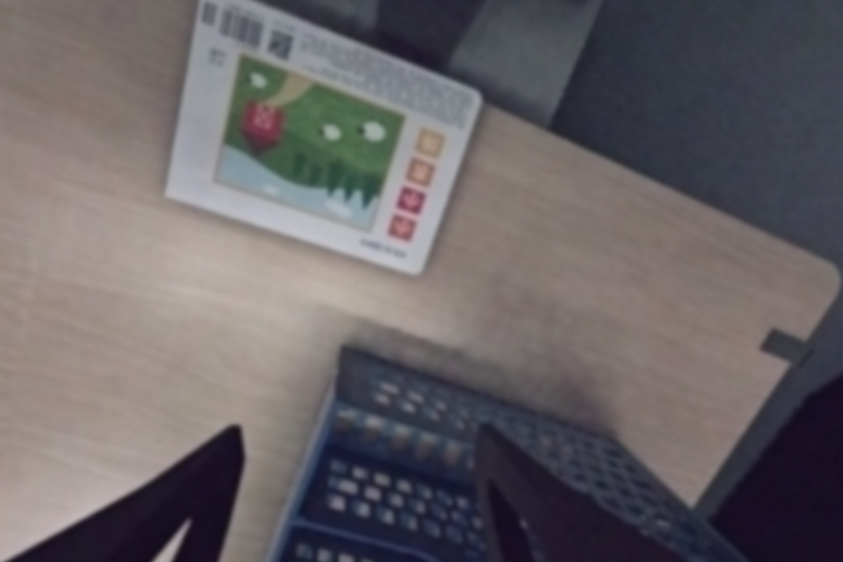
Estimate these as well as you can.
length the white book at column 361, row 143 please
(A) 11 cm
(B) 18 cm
B
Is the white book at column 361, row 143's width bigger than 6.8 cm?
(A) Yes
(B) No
A
